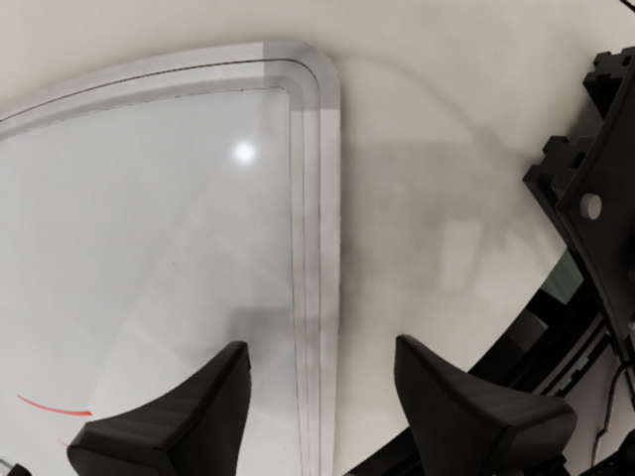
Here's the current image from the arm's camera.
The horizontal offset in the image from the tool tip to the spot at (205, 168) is 43 millimetres left.
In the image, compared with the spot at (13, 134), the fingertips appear lower.
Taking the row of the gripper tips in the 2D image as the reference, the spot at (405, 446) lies below it.
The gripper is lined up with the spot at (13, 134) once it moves 154 millimetres left and 99 millimetres up.
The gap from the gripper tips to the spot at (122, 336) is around 94 millimetres.
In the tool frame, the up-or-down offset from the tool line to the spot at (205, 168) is 71 millimetres up.
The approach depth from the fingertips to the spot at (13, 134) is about 10 millimetres.
